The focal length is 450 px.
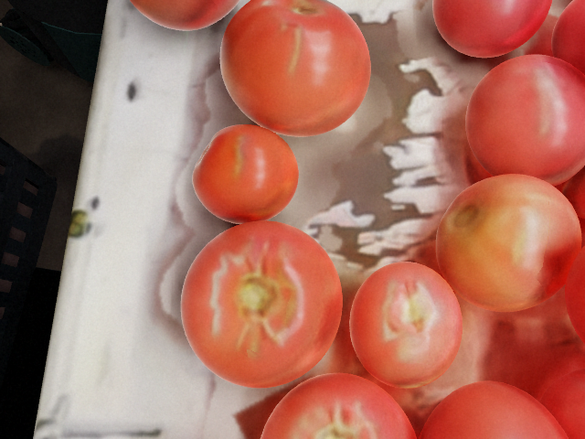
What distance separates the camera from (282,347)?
0.696 ft

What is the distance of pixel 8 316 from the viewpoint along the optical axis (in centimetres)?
46.6

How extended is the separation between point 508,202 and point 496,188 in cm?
1.2

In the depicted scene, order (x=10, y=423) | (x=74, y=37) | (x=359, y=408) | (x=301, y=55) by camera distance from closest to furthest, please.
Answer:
1. (x=359, y=408)
2. (x=301, y=55)
3. (x=10, y=423)
4. (x=74, y=37)

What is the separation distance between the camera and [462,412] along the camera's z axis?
211 millimetres

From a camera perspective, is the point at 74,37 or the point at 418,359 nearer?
the point at 418,359

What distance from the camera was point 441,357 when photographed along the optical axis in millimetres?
228

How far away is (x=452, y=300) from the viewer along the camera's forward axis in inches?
9.39

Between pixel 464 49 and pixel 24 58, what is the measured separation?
4.211 ft

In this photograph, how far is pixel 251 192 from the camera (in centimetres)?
24.5

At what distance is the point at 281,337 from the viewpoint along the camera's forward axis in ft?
0.695

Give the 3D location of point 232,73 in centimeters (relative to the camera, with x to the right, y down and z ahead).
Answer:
(-3.5, -8.4, 26.1)

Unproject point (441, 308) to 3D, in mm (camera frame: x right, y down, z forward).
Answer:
(76, 46, 231)

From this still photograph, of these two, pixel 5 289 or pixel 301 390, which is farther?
pixel 5 289

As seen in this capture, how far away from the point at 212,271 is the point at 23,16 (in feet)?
3.438

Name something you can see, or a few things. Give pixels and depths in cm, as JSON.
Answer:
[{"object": "loose tomato", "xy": [260, 269], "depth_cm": 21.9}]

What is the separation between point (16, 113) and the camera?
1.180m
